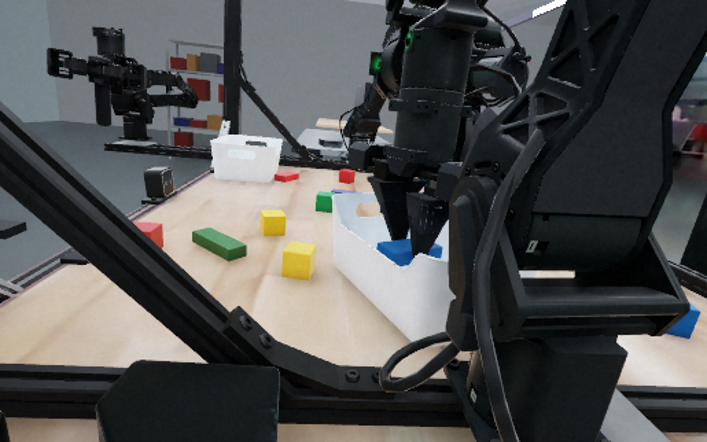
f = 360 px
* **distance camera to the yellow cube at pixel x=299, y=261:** 14.7 inches.
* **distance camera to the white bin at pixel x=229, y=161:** 29.7 inches.
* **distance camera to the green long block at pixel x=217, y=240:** 16.4 inches.
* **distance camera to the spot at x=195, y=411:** 6.2 inches.
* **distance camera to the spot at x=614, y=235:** 6.4 inches.
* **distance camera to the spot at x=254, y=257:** 16.5 inches.
